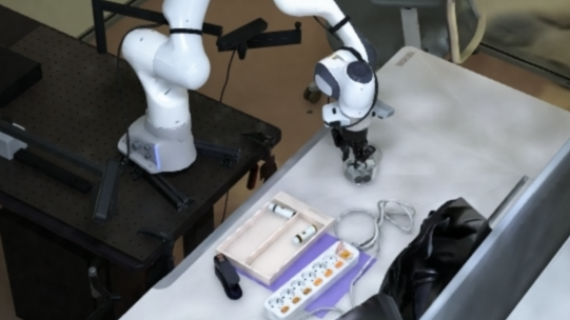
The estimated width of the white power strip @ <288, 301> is 0.08m.
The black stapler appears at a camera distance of 3.51m.
